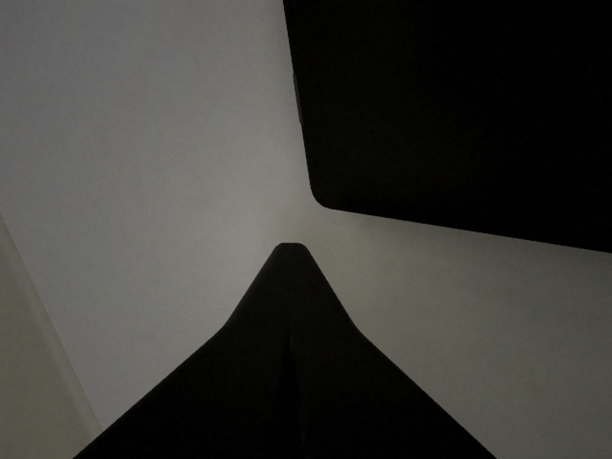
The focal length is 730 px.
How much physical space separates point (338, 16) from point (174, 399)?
91 mm

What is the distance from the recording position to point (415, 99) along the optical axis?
0.133 metres

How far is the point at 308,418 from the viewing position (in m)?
0.062

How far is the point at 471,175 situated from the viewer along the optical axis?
13.2 cm

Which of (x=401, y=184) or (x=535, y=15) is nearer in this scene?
(x=535, y=15)

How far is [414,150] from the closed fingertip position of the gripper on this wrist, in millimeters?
37

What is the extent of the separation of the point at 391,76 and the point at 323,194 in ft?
0.107

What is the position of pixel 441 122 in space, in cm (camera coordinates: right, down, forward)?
(2.4, -1.9, 13.1)

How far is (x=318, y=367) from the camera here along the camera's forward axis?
0.234 feet

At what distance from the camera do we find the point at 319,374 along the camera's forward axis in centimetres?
7.0

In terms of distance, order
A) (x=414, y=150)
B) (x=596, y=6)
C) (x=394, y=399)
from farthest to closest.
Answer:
(x=414, y=150) > (x=596, y=6) > (x=394, y=399)

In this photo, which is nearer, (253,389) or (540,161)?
(253,389)

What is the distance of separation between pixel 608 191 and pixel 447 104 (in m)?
0.031

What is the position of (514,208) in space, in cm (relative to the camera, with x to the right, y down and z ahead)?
(3.7, -0.4, 13.0)

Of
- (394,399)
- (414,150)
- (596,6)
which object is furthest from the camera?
(414,150)

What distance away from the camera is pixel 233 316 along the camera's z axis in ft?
0.275

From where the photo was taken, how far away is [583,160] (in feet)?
0.389

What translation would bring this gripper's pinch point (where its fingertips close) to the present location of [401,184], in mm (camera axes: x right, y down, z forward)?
(21, -16, 25)

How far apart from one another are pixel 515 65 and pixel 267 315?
0.064 m

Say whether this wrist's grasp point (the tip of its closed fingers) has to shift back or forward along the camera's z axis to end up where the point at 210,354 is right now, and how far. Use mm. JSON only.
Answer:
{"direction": "back", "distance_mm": 44}

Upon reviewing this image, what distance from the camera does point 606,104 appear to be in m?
0.113

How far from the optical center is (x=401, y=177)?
5.58 inches

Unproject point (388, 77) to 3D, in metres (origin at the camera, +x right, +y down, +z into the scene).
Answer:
(0.015, -0.028, 0.134)

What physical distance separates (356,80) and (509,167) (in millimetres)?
33

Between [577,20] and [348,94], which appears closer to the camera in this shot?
[577,20]
